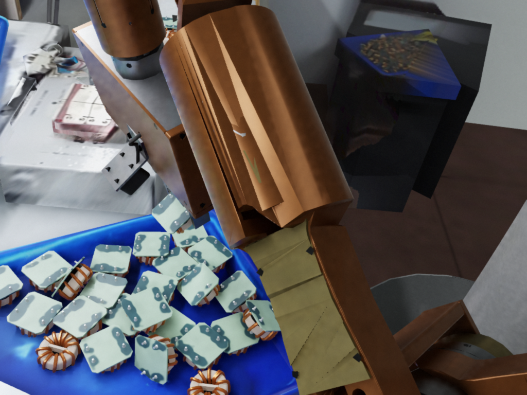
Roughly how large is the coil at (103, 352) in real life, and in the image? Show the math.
Physical size ≈ 3.6 cm
Opposite edges: (87, 360), (127, 341)
Apparent size = √((127 − 87)² + (360 − 341)²) = 44 px
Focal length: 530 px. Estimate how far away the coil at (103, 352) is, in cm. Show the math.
Distance = focal length × physical size / apparent size = 530 × 3.6 / 44 = 43.4 cm
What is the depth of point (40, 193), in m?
0.59
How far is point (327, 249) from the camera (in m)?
0.22
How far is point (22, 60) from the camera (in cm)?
73.0
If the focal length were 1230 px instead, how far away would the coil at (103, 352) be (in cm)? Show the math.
Distance = focal length × physical size / apparent size = 1230 × 3.6 / 44 = 100.6 cm
